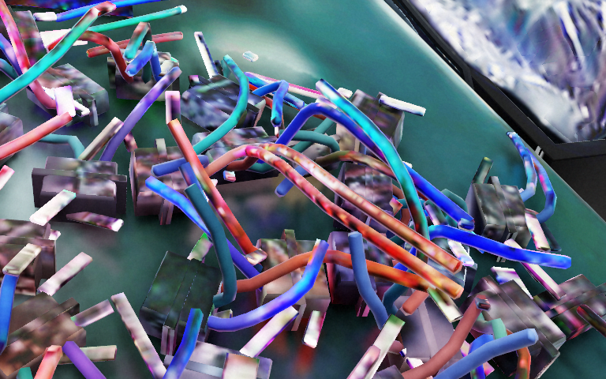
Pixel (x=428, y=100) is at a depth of 29.0 cm.
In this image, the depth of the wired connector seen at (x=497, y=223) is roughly 21.3 cm.
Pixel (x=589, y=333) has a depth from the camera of 20.5 cm.
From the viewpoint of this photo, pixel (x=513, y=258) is 16.5 cm away.
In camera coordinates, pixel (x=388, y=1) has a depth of 38.2 cm.
